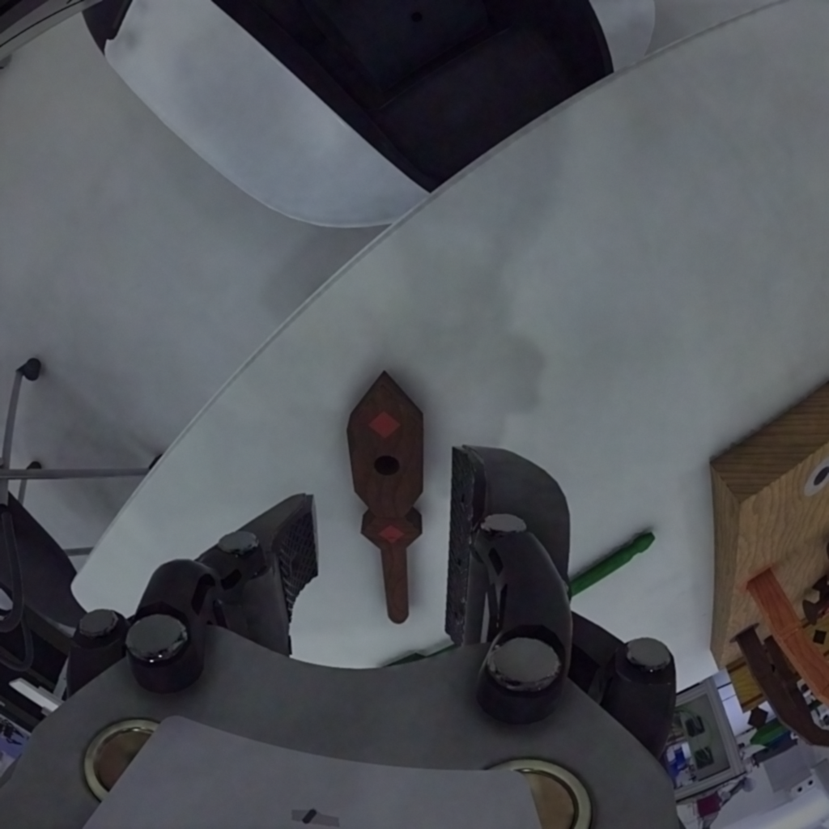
Which way and how far, on each of its three axes, should the hand travel to reach the green rod located at (635, 548)? Use inches. A rough figure will do.
The green rod located at (635, 548) is 4 inches to the right, 2 inches down and 1 inch forward.

Estimate how far the curved brown beam located at (754, 648) sits to the left or right of the gripper tips. Use inches. A rough figure will do.
10 inches to the right, roughly.

Across and up/down, how far is the spot at pixel (668, 546) from where the TCP is pointing? Use inches. A rough figure will do.
6 inches to the right and 2 inches down, roughly.

To aim straight at the spot at pixel (662, 628), how far up or down in the gripper frame should the gripper travel? Use inches. A rough figure will do.
It's 6 inches down.

Checking alignment with the spot at pixel (662, 628): does the arm go left or right?
Right for the spot at pixel (662, 628).

gripper-frame offset to the spot at pixel (622, 334)? Use inches. A rough figure will do.
Move 3 inches to the right, 2 inches up and 0 inches forward.

Quick check: fingertips to the spot at pixel (662, 628), along the approach axis, how far? Use inches. A rough figure will do.
3 inches more.

